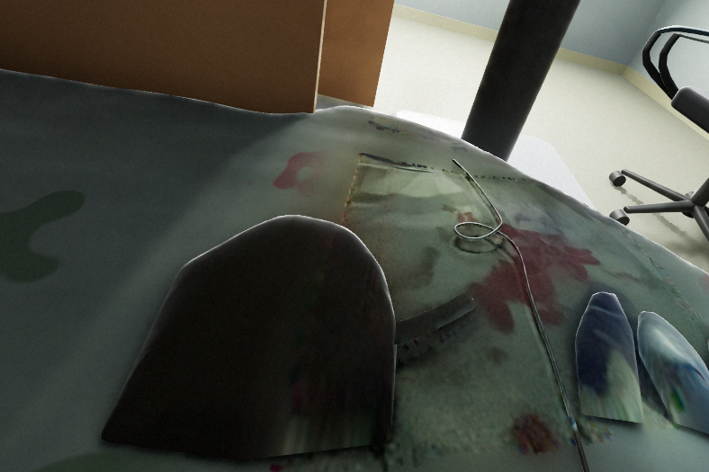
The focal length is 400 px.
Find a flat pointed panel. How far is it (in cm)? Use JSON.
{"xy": [594, 346], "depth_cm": 34.1}
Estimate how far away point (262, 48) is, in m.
0.523
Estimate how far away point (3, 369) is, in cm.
23.3
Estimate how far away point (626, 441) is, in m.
0.297
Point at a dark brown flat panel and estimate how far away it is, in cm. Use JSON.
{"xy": [265, 382], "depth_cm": 24.3}
